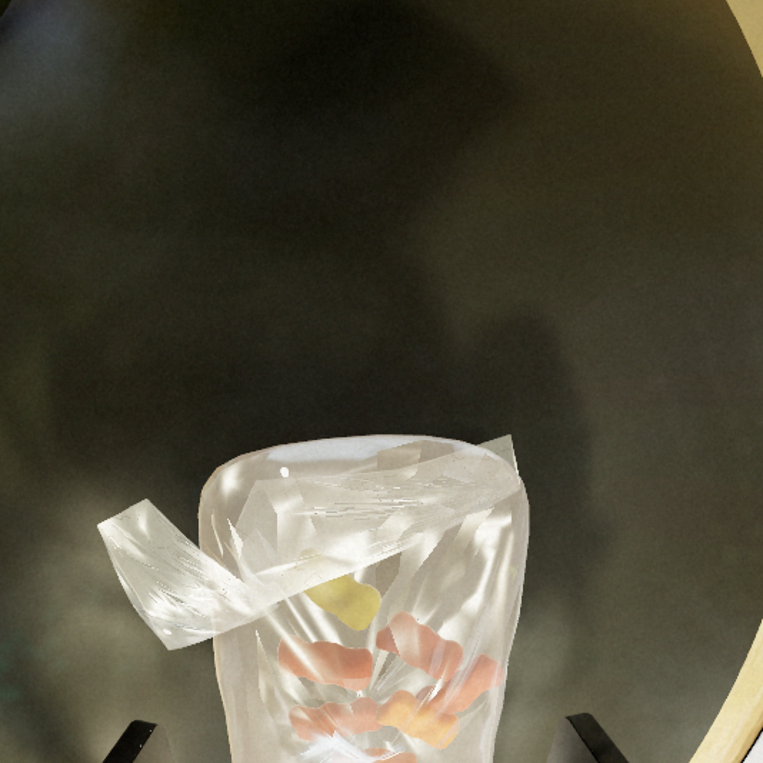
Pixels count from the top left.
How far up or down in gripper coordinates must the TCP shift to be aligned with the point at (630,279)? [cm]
up: 11.8
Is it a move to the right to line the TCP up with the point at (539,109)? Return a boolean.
True
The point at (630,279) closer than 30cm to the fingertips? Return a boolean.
True
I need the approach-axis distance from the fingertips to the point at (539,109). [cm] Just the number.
2.9
